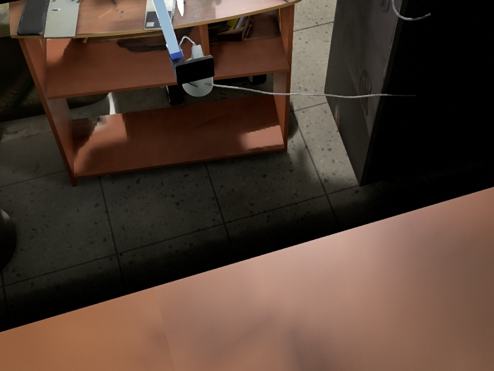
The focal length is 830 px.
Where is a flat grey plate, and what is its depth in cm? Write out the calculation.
Location: (58, 9)
Endpoints: (46, 16), (76, 20)
Span in the image = sqrt((76 - 46)^2 + (20 - 16)^2) = 30 px
Actual span: about 7.5 cm
Distance from the camera = focal length * actual span / span in the image = 830 * 7.5 / 30 = 207.5 cm
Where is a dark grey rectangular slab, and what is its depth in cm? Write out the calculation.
Location: (37, 7)
Endpoints: (22, 12), (46, 17)
Span in the image = sqrt((46 - 22)^2 + (17 - 12)^2) = 25 px
Actual span: about 6.2 cm
Distance from the camera = focal length * actual span / span in the image = 830 * 6.2 / 25 = 205.8 cm
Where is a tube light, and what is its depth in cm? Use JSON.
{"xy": [174, 54], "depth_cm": 176.8}
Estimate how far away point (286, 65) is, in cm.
228.3
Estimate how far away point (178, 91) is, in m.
2.647
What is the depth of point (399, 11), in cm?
194.8
